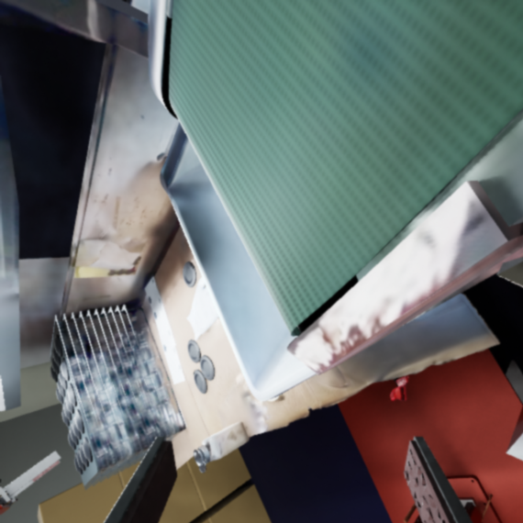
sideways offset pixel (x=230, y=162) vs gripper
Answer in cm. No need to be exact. Left: 6cm
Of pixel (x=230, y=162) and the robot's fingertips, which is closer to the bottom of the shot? The robot's fingertips
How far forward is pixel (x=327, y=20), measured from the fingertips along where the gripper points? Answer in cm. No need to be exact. Approximately 12cm
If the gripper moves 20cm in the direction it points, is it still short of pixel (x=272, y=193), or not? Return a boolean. False
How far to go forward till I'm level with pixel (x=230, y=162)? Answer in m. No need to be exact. Approximately 0.21m
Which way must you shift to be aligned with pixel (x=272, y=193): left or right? Left
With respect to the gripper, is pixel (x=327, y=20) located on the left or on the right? Right
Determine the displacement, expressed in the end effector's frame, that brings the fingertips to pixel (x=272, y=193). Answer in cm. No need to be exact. Left: 2cm, then up: 10cm, then forward: 16cm
